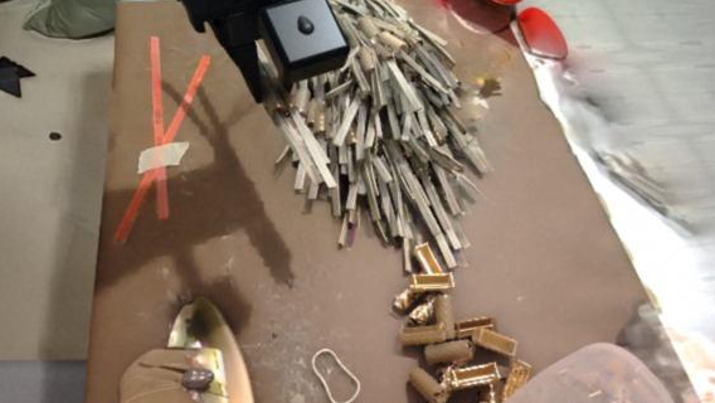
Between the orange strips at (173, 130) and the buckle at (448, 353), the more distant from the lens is the orange strips.
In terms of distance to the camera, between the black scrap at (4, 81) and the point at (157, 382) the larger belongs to the black scrap at (4, 81).
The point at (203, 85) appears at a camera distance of 58 cm.
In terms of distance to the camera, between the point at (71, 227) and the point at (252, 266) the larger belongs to the point at (71, 227).
